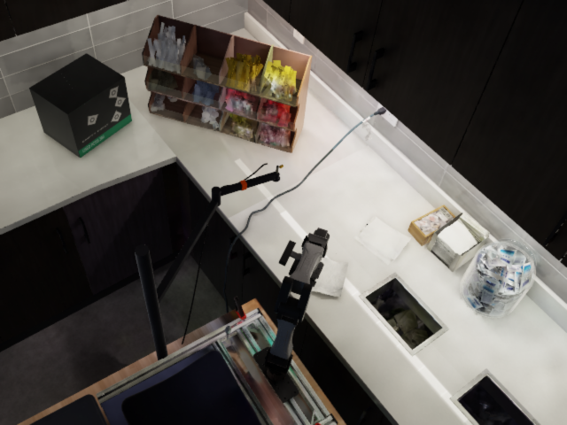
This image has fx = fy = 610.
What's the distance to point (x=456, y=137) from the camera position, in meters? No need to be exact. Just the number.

1.8

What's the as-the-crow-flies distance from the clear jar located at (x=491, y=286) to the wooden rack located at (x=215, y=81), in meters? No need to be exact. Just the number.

1.3

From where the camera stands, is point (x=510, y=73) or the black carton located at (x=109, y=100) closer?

point (x=510, y=73)

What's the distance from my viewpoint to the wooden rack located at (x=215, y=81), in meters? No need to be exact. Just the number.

2.5

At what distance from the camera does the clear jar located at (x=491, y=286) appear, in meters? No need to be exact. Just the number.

2.1

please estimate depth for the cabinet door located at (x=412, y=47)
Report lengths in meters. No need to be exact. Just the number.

1.8

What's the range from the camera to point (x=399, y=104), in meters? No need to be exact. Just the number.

1.9

